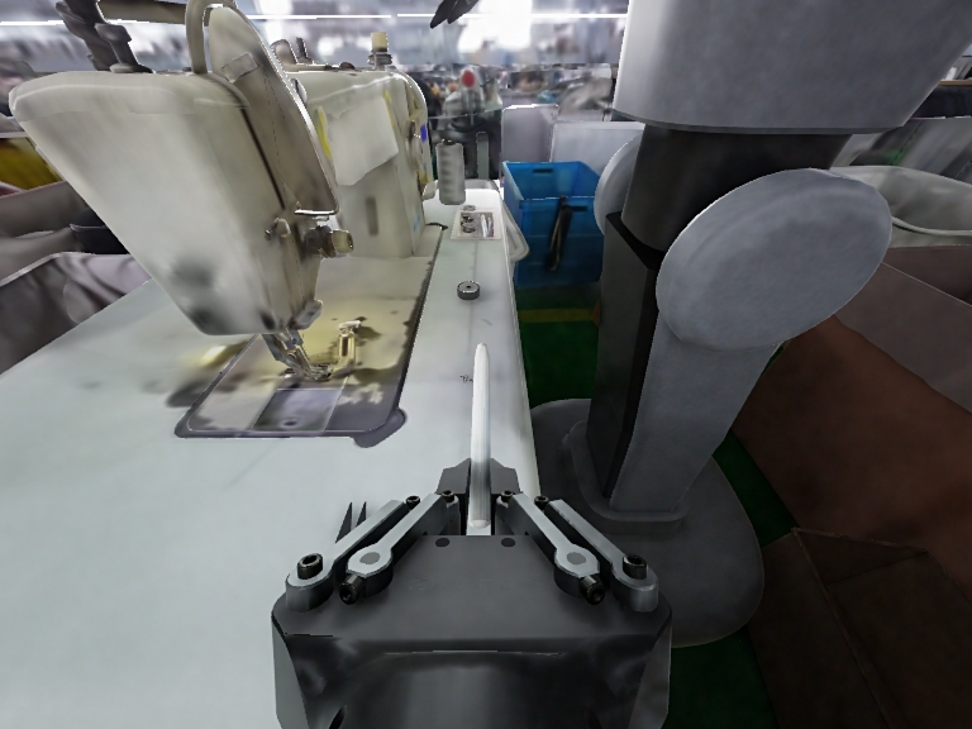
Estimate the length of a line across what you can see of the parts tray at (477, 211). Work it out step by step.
Physical size ≈ 9.0 cm
Opposite edges: (454, 223), (499, 223)
Apparent size = 499 - 454 = 45 px
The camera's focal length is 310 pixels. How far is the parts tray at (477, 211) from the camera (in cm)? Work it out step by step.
Distance = focal length × physical size / apparent size = 310 × 9.0 / 45 = 62.0 cm
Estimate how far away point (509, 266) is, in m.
0.49
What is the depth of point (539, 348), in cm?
147.4
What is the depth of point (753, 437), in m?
1.04
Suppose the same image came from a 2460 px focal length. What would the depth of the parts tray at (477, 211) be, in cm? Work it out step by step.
Distance = focal length × physical size / apparent size = 2460 × 9.0 / 45 = 492.0 cm
